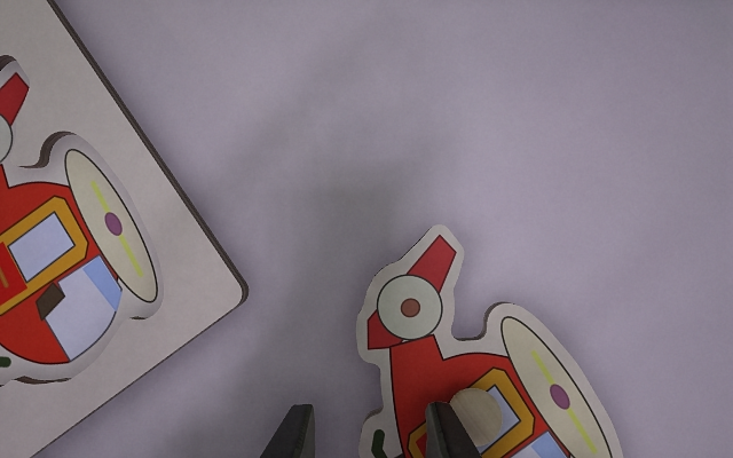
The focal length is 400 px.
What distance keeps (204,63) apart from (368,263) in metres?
0.071

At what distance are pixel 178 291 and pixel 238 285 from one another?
0.015 metres

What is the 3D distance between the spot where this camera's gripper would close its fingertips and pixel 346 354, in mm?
17

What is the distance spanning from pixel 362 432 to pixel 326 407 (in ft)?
0.037

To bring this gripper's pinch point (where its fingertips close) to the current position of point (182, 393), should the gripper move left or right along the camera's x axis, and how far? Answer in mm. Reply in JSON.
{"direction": "left", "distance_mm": 49}

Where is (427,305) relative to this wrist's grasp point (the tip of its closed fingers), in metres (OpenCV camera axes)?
(0.015, -0.026, 0.006)

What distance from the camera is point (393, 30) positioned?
0.358 ft

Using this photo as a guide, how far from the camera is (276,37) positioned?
0.109 metres

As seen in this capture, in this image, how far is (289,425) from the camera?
8.3 centimetres

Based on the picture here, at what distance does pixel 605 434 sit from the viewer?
0.322 ft

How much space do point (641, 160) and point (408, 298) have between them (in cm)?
7.2

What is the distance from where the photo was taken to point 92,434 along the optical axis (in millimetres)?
104

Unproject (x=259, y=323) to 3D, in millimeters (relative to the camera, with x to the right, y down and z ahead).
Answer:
(-28, 25, 105)

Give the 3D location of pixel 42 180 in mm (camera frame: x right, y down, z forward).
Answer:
(-86, -13, 106)

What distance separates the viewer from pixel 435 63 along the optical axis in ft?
0.355

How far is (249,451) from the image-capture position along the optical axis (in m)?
0.103

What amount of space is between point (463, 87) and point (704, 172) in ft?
0.222

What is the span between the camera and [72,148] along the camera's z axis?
10.6 cm

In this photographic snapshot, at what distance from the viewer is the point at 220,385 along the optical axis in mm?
104

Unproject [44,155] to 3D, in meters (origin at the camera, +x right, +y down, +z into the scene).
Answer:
(-0.085, -0.019, 0.104)

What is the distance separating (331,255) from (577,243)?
0.065 m
